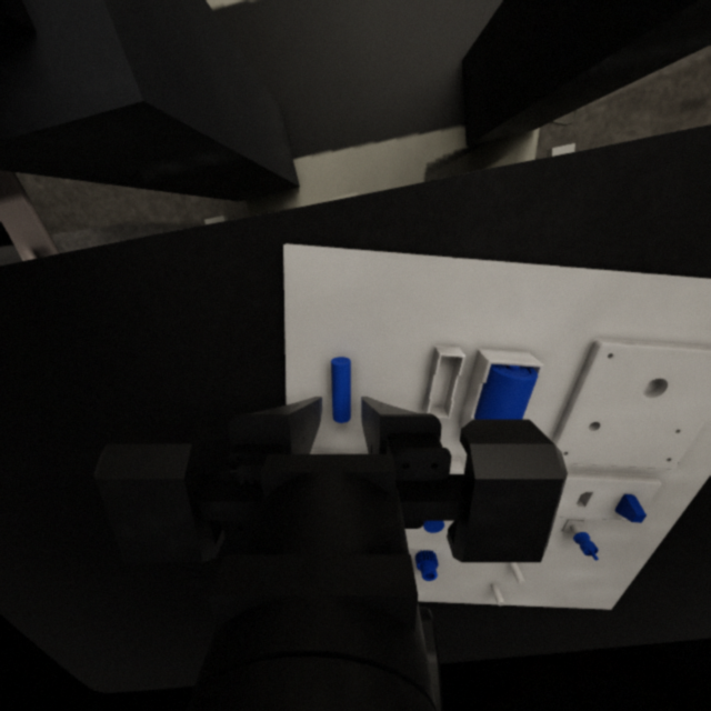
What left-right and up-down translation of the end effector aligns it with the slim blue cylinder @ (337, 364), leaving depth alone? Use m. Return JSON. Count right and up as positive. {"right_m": -0.003, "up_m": 0.025}
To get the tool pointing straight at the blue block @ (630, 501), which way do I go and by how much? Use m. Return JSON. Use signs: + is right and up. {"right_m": 0.253, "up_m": -0.110}
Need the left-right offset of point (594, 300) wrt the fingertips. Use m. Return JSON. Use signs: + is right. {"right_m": 0.175}
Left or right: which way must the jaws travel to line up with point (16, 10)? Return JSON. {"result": "left"}
